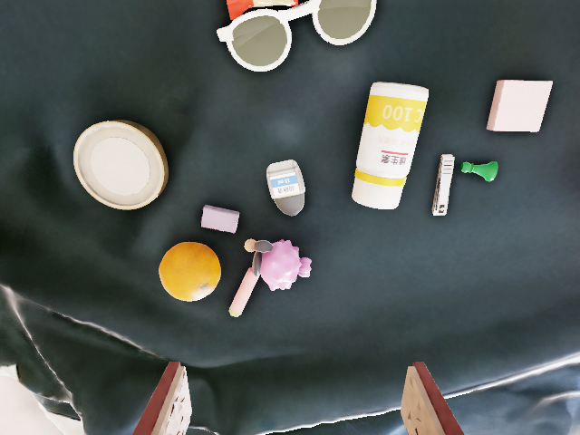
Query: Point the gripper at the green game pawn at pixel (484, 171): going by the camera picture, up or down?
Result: Up
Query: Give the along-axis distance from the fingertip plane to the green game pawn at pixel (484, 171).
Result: 187 millimeters
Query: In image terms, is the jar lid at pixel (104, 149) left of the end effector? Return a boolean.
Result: True
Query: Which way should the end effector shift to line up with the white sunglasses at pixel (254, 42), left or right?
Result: Left
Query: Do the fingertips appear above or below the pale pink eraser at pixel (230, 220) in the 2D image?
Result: Below
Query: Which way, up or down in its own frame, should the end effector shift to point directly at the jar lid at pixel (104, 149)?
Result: Up
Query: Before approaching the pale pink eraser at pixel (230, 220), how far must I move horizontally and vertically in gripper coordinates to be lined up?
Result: 56 millimeters left, then 12 millimeters down
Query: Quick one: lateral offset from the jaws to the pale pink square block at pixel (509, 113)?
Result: 173 millimeters right
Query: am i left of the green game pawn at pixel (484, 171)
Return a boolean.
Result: True
